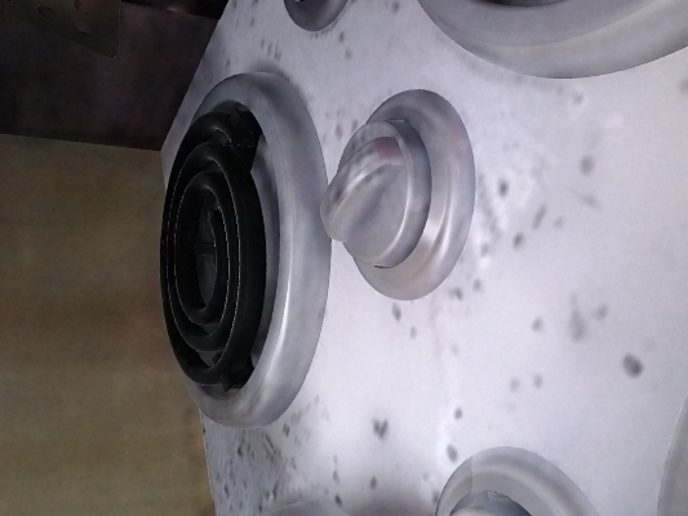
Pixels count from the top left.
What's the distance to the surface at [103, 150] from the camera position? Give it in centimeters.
Around 36.5cm
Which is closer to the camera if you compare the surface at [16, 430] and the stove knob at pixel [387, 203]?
The stove knob at pixel [387, 203]
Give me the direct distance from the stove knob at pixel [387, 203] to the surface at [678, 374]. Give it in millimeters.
Around 78mm
